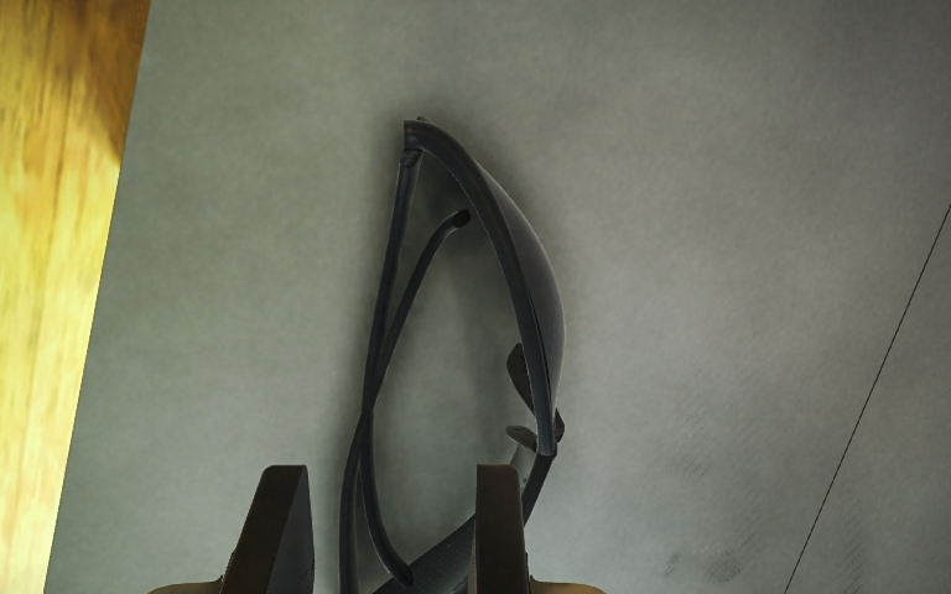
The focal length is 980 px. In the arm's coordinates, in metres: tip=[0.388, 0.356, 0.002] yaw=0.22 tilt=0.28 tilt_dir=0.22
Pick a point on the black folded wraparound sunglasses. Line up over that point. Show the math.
Black folded wraparound sunglasses: at (452, 569)
Where the gripper would land: (322, 314)
Error right in the picture: about 0.029 m
Error up in the picture: about -0.071 m
Picture right, in the arm's axes = (cos(yaw), sin(yaw)) = (cos(0.22), sin(0.22)) = (0.976, 0.218)
Picture up, in the arm's axes = (-sin(yaw), cos(yaw)) = (-0.218, 0.976)
Move = error right * picture right + error up * picture up = 0.029 * (0.976, 0.218) + (-0.071) * (-0.218, 0.976) = (0.044, -0.063) m
Target = tip + move = (0.388, 0.356) + (0.044, -0.063) = (0.432, 0.293) m
Length of the move = sqrt(0.044^2 + (-0.063)^2) = 0.077 m
Lined up before the move (within 0.02 m)? 0.077 >= 0.02, so no
